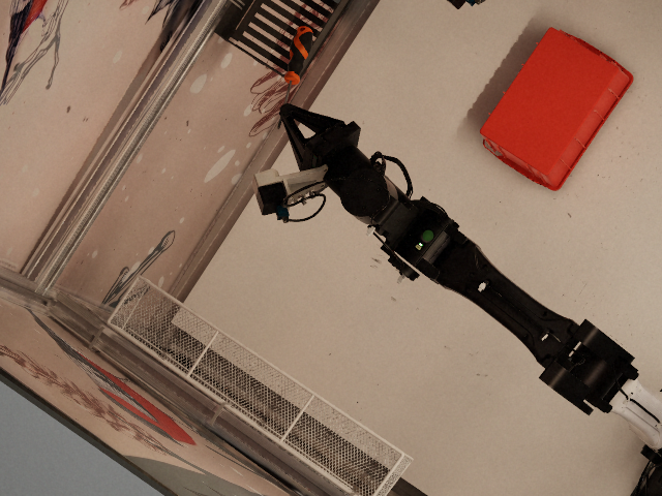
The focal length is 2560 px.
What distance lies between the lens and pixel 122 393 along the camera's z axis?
313.1 centimetres

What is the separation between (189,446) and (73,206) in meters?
0.42

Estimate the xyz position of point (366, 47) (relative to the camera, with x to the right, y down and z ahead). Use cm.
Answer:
(5.1, -28.9, 367.5)

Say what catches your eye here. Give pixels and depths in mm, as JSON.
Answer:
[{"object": "white wire basket", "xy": [280, 443], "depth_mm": 3211}, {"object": "red bin", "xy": [583, 98], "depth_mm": 3498}, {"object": "black basket", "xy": [238, 8], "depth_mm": 3319}]

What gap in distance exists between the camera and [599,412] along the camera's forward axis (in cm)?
347.1

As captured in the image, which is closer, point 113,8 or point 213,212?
point 113,8

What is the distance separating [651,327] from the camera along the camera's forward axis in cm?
347.3

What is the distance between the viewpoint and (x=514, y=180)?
11.715 ft

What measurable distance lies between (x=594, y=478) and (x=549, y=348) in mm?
482

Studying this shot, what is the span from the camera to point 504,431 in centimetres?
350.6

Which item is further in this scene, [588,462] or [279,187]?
[588,462]

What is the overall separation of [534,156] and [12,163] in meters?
0.76

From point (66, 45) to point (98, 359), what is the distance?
42.5cm

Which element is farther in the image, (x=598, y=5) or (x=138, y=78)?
(x=598, y=5)

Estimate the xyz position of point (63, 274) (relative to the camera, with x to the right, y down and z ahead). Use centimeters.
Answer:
(-35.8, 3.5, 342.5)

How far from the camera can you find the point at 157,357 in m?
3.29

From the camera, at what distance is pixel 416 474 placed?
353.2 cm

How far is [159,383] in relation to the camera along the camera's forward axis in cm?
328.2
